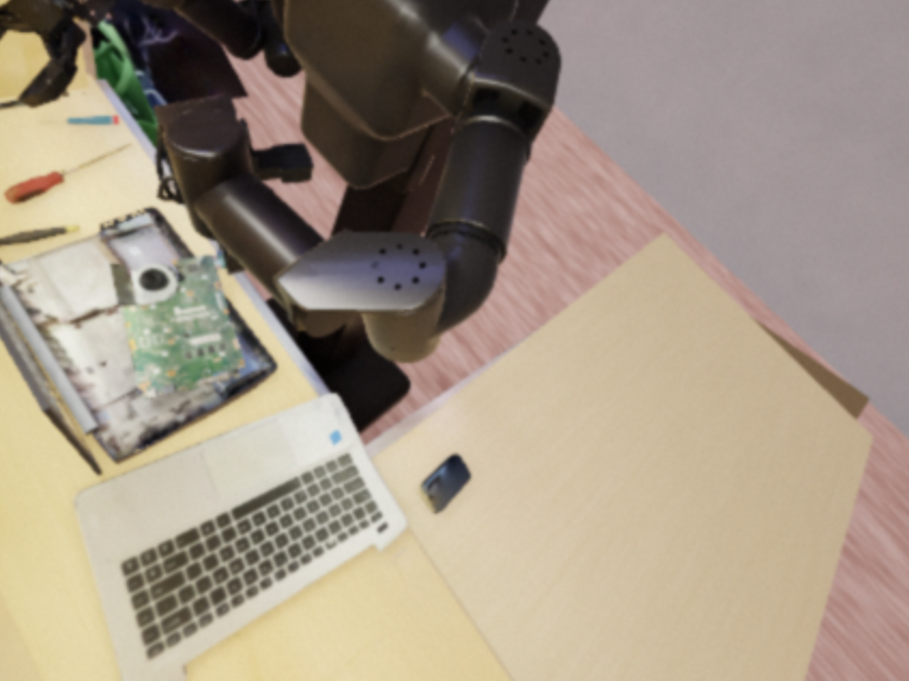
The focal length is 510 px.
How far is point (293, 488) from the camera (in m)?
0.694
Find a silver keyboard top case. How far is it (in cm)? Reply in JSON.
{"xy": [273, 482], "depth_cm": 69.0}
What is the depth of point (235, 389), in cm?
74.9
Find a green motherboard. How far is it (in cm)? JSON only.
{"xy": [185, 325], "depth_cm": 72.4}
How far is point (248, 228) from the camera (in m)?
0.482
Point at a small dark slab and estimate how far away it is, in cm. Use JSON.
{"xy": [458, 477], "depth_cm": 78.3}
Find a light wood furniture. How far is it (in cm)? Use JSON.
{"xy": [381, 441], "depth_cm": 79.0}
